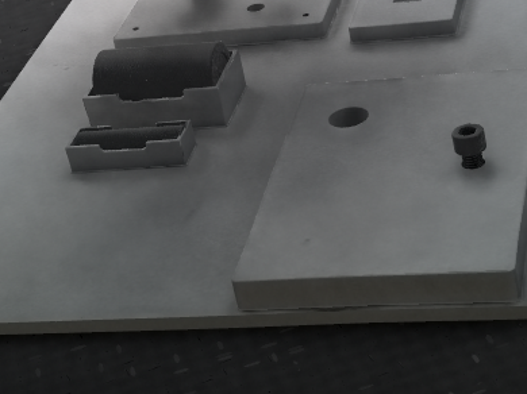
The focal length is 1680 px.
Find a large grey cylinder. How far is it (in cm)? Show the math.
Pixel: (122, 66)
Endpoints: (159, 45), (162, 98)
Apparent size = sqrt((162 - 159)^2 + (98 - 45)^2) = 53 px
Physical size: about 2.5 cm
Depth = focal length * physical size / apparent size = 1680 * 2.5 / 53 = 79.2 cm
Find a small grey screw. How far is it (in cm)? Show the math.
Pixel: (465, 135)
Endpoints: (466, 124), (474, 168)
Apparent size = sqrt((474 - 466)^2 + (168 - 124)^2) = 45 px
Physical size: about 1.8 cm
Depth = focal length * physical size / apparent size = 1680 * 1.8 / 45 = 67.2 cm
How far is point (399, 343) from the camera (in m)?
0.599
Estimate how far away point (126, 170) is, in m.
0.738
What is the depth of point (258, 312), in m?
0.621
